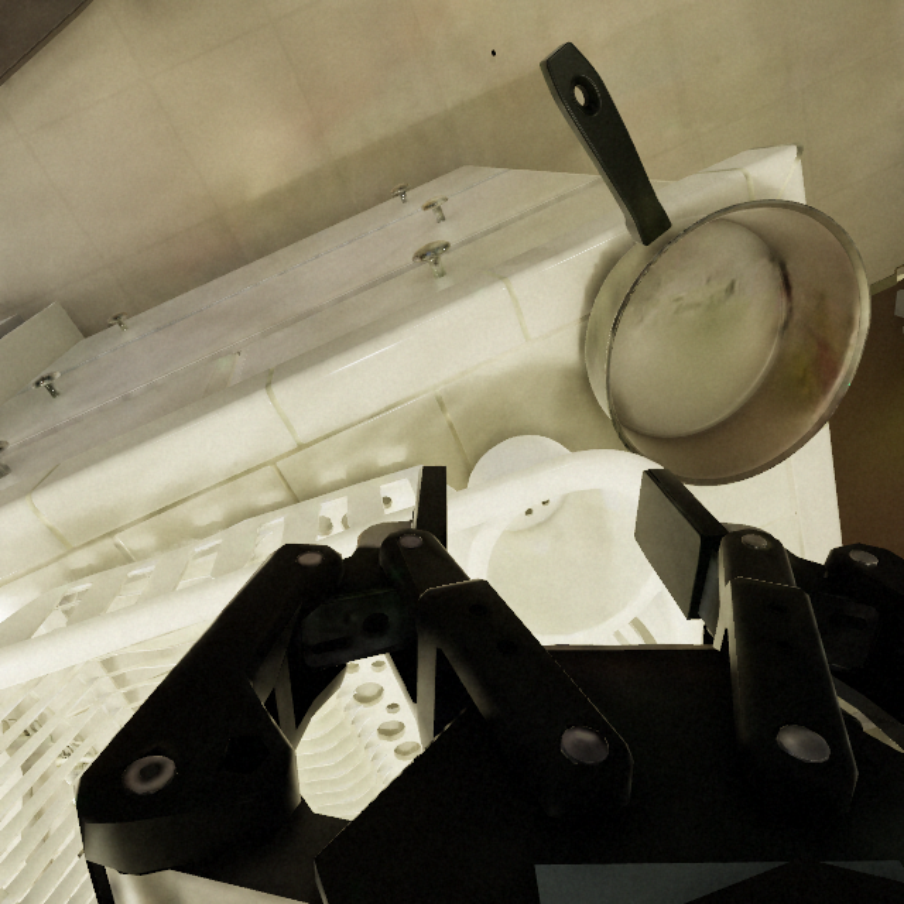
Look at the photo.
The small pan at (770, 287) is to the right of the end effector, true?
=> yes
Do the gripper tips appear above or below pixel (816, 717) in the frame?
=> above
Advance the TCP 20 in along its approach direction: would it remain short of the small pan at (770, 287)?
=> no
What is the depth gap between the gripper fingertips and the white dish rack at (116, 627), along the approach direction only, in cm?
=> 8.8 cm
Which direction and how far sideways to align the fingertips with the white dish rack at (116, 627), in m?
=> left: 0.176 m
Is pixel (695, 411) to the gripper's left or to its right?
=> right
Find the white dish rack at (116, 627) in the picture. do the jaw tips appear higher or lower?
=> higher
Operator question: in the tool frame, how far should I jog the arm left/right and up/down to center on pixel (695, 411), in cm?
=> right: 15.2 cm and down: 6.2 cm
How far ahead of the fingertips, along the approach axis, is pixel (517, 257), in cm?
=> 27.6 cm
